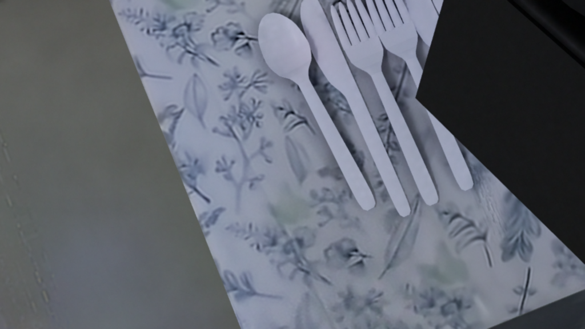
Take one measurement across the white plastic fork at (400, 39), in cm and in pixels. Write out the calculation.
Real span ≈ 2.4 cm
Endpoints: (385, 46), (416, 34)
Apparent span = √((416 - 385)² + (46 - 34)²) = 33 px
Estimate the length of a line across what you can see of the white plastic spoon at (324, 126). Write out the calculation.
Real span ≈ 15.4 cm
Endpoints: (267, 13), (366, 210)
Apparent span = √((366 - 267)² + (210 - 13)²) = 220 px
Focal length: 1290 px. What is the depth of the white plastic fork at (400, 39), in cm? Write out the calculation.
Distance = focal length · real span / apparent span = 1290 · 2.4 / 33 = 93.8 cm
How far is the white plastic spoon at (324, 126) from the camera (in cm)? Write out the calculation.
Distance = focal length · real span / apparent span = 1290 · 15.4 / 220 = 90.3 cm
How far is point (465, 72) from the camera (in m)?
0.398
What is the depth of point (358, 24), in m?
0.902
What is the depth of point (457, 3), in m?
0.387
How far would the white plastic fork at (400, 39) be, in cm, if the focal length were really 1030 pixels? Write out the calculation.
Distance = focal length · real span / apparent span = 1030 · 2.4 / 33 = 74.9 cm
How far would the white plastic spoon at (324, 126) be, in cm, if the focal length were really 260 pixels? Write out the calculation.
Distance = focal length · real span / apparent span = 260 · 15.4 / 220 = 18.2 cm
